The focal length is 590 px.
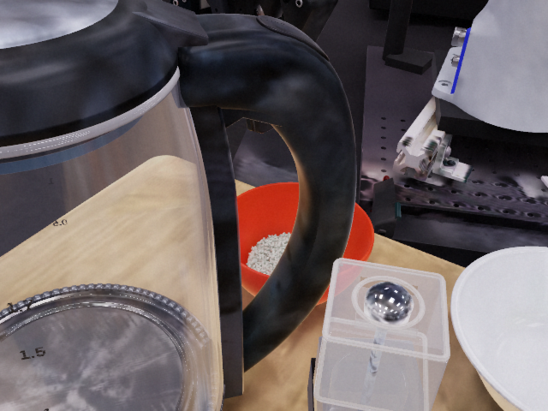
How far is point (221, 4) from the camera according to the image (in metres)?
0.375

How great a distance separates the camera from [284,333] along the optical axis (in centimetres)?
32.2

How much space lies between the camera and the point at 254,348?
322 mm

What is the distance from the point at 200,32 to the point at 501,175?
1.863ft

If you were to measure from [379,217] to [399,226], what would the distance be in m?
0.061

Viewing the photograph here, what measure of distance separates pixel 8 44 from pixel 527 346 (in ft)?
1.207

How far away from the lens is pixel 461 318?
0.359 m

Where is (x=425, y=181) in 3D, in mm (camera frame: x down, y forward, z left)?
(-27, 678, -172)

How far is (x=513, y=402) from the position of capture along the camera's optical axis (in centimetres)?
30.9

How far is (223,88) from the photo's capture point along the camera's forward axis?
0.718 ft

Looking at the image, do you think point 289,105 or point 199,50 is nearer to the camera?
point 199,50

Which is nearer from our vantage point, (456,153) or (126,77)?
(126,77)

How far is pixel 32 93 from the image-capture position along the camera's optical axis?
6.39 inches

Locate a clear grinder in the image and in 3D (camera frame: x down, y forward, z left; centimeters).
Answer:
(370, 348), at (4.9, 20.3, -3.3)

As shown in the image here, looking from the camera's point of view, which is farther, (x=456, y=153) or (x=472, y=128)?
(x=456, y=153)

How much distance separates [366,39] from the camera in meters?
1.074

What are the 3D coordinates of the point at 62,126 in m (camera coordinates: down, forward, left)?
(-0.022, 0.166, 0.059)

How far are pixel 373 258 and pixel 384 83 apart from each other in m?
0.481
